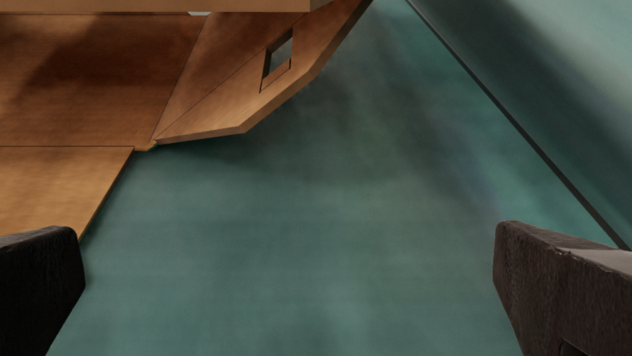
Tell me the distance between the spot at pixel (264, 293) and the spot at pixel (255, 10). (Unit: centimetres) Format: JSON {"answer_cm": 8.7}
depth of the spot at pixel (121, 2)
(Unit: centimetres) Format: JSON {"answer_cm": 9.5}
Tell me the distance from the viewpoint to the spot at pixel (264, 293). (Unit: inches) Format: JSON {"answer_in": 6.5}
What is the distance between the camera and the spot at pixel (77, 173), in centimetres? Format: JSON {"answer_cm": 21.3}
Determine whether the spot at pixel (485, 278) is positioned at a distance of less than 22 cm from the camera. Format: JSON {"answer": true}
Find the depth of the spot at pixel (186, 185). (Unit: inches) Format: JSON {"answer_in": 8.3}
